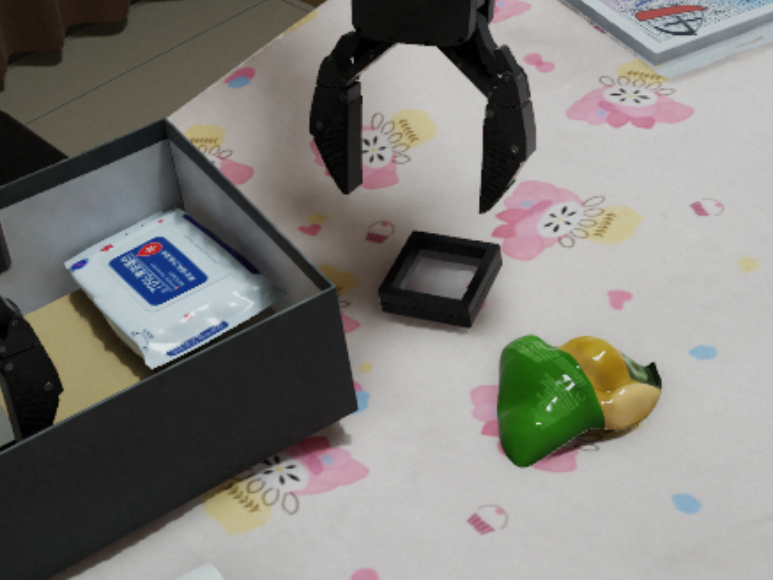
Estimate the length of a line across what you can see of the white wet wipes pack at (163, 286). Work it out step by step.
Actual span ≈ 10.0 cm
Opposite edges: (107, 320), (229, 247)
Span in the image = √((229 - 107)² + (320 - 247)²) = 142 px
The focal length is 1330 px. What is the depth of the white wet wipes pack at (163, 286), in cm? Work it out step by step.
Distance from the camera = focal length × actual span / span in the image = 1330 × 10.0 / 142 = 93.7 cm
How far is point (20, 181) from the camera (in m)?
0.93
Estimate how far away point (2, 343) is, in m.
0.71
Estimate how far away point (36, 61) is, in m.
2.48
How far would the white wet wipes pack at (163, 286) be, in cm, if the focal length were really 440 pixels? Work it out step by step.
Distance from the camera = focal length × actual span / span in the image = 440 × 10.0 / 142 = 31.0 cm
